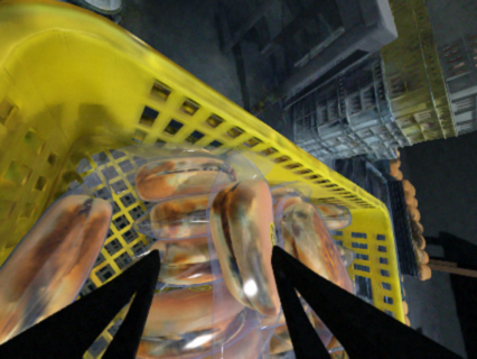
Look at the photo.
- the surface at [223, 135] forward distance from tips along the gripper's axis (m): 0.096
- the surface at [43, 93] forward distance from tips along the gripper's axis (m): 0.036
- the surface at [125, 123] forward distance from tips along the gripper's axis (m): 0.106
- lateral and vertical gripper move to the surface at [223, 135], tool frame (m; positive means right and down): (0.007, -0.066)
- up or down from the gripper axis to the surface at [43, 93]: up
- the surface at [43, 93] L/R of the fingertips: left
